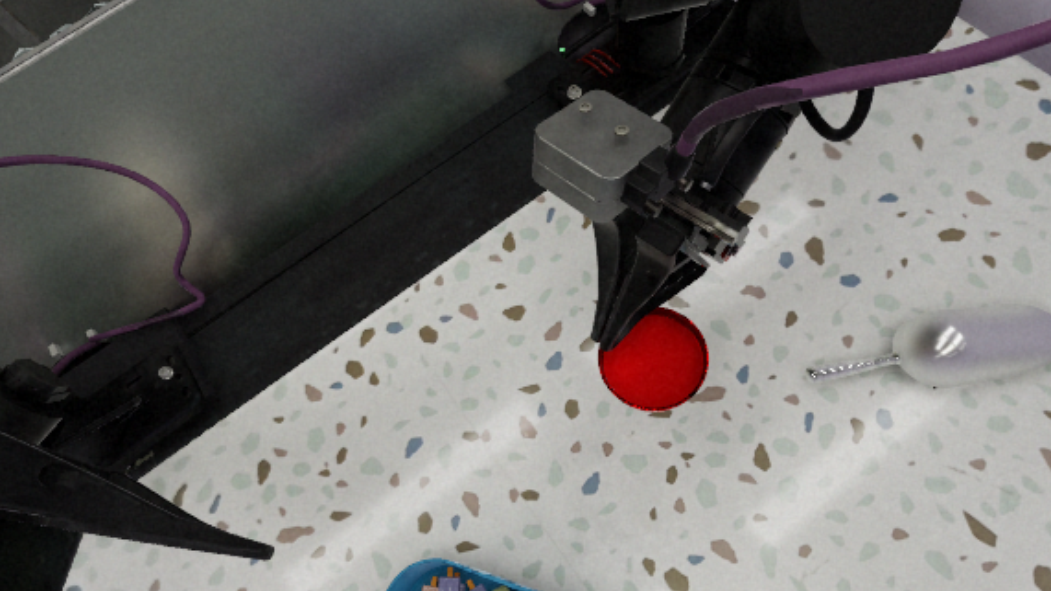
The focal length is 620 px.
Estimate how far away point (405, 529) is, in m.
0.48
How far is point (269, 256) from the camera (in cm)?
58.7
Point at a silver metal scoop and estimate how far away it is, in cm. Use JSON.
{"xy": [941, 345], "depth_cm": 44.3}
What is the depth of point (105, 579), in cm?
50.3
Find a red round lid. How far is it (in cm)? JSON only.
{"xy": [670, 370], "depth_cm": 38.3}
